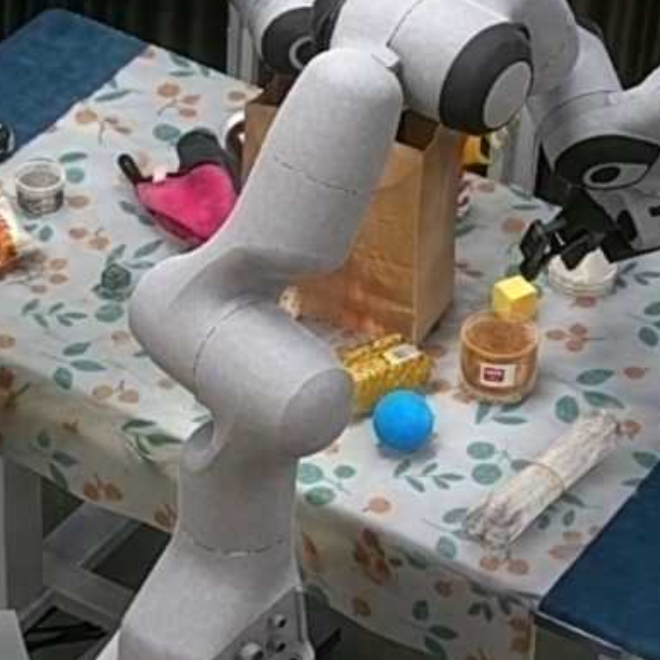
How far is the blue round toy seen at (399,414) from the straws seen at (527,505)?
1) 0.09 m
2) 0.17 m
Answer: 2
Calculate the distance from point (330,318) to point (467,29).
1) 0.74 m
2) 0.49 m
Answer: 1
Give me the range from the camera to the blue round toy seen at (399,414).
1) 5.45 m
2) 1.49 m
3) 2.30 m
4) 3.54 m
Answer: 4
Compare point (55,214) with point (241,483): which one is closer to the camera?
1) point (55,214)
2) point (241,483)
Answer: 2
